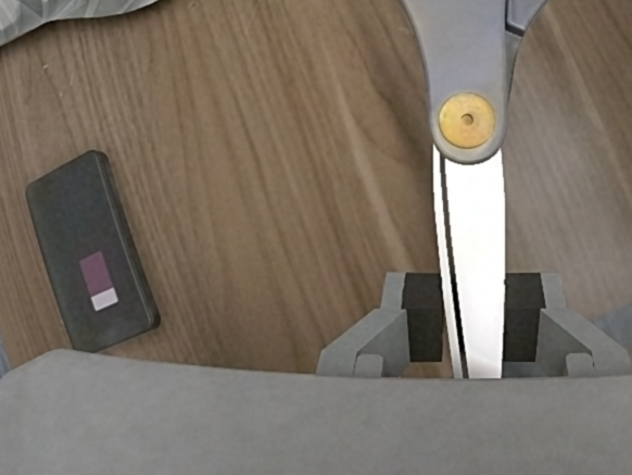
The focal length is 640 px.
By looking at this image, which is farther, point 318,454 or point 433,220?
point 433,220

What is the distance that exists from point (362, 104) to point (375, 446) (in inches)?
8.52

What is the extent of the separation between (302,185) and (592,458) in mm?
226

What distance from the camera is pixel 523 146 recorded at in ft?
0.917

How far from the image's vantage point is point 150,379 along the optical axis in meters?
0.125

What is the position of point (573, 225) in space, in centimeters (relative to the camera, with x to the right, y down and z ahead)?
(11.6, -0.4, 27.4)

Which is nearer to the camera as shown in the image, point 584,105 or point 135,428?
point 135,428

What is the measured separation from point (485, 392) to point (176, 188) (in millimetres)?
240

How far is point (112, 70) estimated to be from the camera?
335 millimetres

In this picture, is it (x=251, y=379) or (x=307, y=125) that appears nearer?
(x=251, y=379)

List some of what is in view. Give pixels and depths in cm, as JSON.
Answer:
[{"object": "small dark flat block", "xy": [100, 283], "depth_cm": 32.4}, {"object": "scissors", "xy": [467, 113], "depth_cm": 15.2}]

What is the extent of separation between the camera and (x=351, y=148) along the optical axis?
0.300m

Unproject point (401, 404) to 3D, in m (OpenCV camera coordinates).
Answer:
(0.014, 0.030, 0.113)

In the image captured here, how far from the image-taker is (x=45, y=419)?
11.8 centimetres

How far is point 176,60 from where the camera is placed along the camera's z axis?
0.325m

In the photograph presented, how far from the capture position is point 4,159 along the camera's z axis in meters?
0.356

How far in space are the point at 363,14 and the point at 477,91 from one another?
16.3 cm

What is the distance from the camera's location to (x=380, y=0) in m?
0.296
